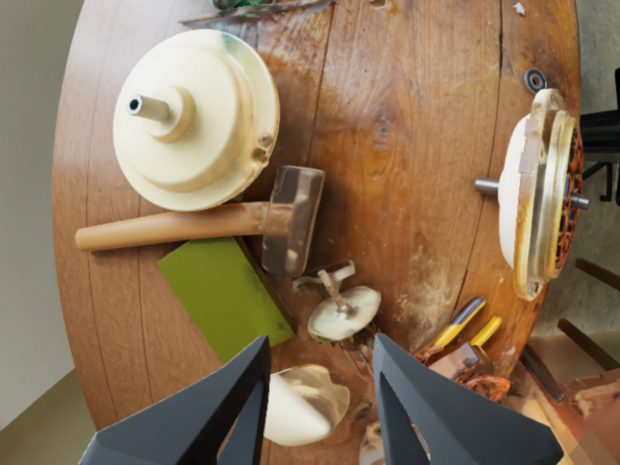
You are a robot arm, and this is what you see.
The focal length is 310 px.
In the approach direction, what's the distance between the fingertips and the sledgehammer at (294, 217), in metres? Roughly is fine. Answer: 0.17 metres ahead.
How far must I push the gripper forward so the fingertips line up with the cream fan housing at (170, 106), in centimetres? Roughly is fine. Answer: About 15 centimetres.
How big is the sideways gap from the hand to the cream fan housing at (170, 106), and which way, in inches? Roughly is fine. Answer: 5 inches left.
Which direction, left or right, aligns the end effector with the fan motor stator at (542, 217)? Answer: Right, no doubt.
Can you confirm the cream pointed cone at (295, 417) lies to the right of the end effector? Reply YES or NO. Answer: NO.
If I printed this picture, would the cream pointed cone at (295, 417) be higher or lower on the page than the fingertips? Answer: The cream pointed cone at (295, 417) is lower in the picture.
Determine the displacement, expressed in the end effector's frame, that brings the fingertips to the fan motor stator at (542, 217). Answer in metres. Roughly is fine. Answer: It's 0.16 metres right, 0.03 metres up and 0.08 metres forward in the gripper's frame.
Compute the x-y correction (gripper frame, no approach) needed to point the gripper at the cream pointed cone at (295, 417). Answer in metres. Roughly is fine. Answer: The alignment correction needed for the cream pointed cone at (295, 417) in the gripper's frame is 0.02 metres left and 0.20 metres down.
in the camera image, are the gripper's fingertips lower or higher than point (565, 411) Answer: In the camera image, the gripper's fingertips appear higher than point (565, 411).
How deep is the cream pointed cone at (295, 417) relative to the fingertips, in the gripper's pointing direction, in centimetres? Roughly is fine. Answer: 11 centimetres along the approach axis.
